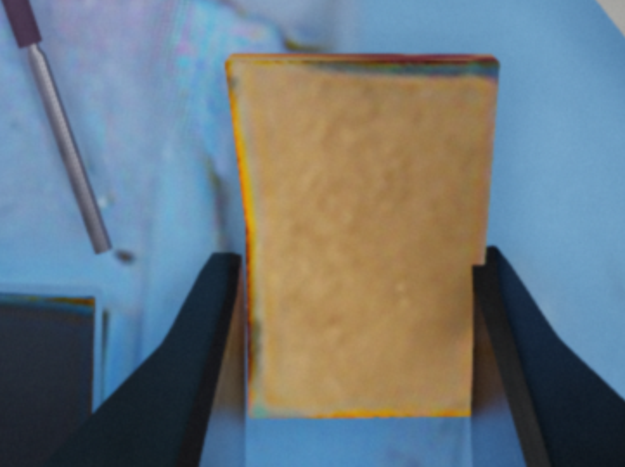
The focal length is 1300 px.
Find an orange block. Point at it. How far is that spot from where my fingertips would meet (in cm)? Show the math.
Where the fingertips would meet: pixel (359, 322), depth ≈ 20.4 cm
Orange block: pixel (335, 317), depth ≈ 19.3 cm
Ahead = object depth - fingertip depth = 19.3 - 20.4 = -1.1 cm
Right of the fingertips ≈ -0.4 cm
Down from the fingertips ≈ -0.3 cm
Distance = sqrt(ahead^2 + right^2 + down^2) = sqrt((-1.1)^2 + (-0.4)^2 + (-0.3)^2) = 1.2 cm
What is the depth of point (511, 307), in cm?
18.1
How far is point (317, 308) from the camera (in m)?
0.193
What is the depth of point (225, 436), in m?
0.173
